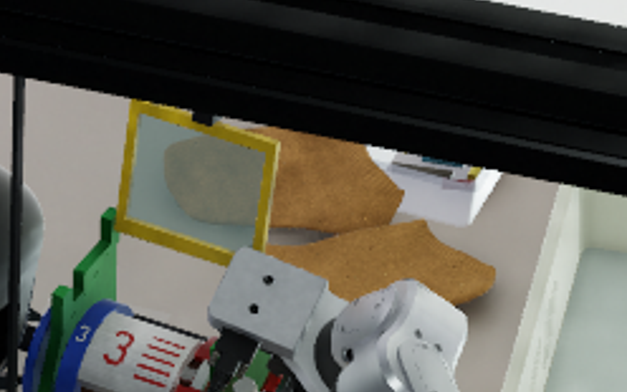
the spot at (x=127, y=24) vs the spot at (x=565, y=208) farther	The spot at (x=565, y=208).
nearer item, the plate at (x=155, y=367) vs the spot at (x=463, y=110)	The spot at (x=463, y=110).
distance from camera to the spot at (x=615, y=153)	148 cm.
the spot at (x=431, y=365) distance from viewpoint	253 cm.
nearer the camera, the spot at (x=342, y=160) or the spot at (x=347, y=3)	The spot at (x=347, y=3).
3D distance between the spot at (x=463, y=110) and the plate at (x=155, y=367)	130 cm.
